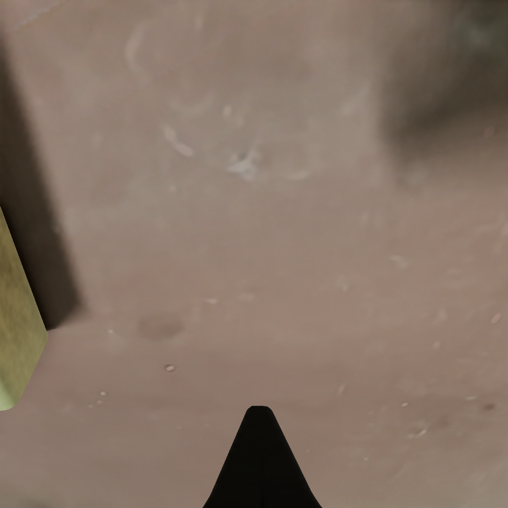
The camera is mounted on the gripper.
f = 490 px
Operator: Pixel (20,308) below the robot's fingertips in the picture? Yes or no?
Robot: No.
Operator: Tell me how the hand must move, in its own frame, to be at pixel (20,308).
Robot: 83 millimetres left; 14 millimetres down; 68 millimetres forward.
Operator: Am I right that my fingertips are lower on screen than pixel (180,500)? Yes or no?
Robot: No.
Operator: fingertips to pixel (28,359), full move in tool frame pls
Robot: 83 millimetres left; 33 millimetres down; 64 millimetres forward.
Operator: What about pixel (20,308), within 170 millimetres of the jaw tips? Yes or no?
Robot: Yes.
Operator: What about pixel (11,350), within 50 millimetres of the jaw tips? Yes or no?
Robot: No.
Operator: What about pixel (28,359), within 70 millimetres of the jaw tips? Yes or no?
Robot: No.
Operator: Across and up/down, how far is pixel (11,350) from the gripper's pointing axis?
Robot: 83 millimetres left; 23 millimetres down.
